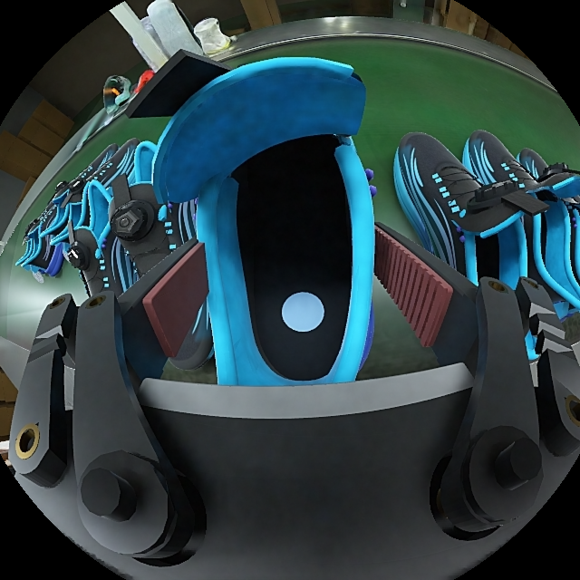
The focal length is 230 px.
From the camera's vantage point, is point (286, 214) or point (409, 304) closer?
point (409, 304)

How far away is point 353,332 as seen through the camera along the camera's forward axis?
0.084 metres

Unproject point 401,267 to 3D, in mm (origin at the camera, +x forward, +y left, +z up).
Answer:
(77, -41, 8)

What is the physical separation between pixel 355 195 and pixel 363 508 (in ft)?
0.281

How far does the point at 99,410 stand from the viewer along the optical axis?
0.018 metres

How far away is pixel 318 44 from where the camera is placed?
32.7 cm

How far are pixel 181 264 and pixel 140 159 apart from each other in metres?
0.253

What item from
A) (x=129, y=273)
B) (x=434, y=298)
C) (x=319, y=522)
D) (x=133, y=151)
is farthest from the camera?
(x=133, y=151)

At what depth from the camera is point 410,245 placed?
0.256 feet

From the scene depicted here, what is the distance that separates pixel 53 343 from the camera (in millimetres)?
27

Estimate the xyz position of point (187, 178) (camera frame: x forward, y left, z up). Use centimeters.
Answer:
(7.5, 3.9, 4.3)

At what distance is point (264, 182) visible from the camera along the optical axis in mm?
165

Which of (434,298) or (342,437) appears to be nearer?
(342,437)

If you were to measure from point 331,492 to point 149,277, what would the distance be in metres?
0.069

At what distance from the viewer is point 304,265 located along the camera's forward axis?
0.152 metres

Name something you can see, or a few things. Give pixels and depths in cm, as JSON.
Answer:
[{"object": "shoe", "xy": [314, 273], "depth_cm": 15.1}]

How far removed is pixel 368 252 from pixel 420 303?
0.092ft

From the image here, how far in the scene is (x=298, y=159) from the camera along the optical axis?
0.529ft
